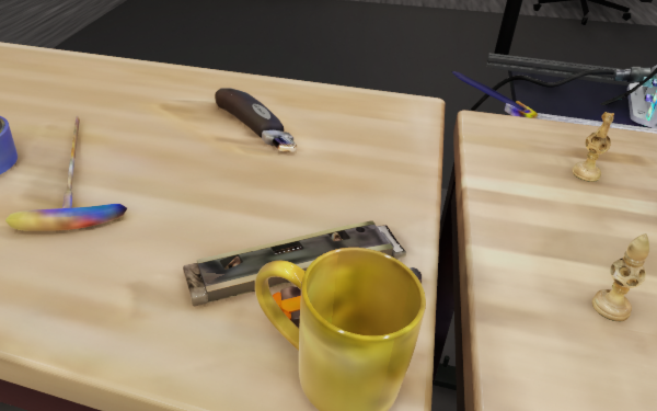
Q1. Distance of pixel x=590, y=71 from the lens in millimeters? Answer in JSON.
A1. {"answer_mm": 1074}

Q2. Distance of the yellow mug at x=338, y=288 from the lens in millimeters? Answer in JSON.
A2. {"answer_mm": 451}

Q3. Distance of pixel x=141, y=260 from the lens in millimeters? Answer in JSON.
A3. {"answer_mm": 539}

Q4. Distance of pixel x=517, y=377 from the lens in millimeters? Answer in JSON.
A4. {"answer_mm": 478}

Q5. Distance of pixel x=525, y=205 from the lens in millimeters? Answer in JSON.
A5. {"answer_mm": 662}

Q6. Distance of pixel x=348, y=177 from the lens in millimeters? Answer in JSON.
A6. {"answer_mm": 681}

